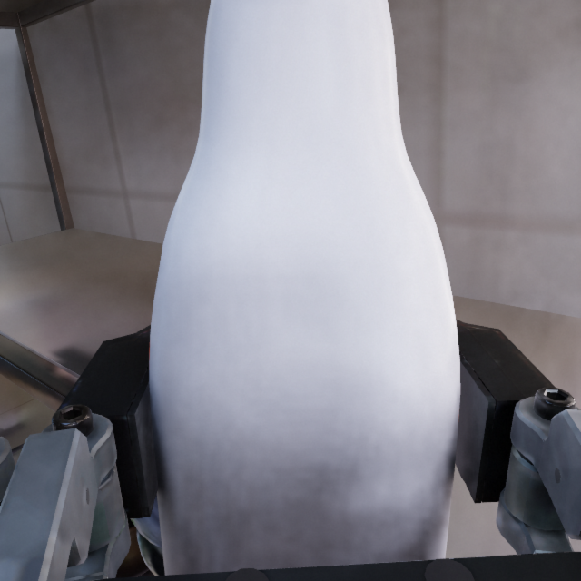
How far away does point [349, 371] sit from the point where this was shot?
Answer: ~3.0 in
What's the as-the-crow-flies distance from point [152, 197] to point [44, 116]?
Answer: ~13.5 in
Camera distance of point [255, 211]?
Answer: ~3.2 in
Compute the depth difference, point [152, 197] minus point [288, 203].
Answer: ~31.2 in
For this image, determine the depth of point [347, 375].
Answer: ~2.9 in
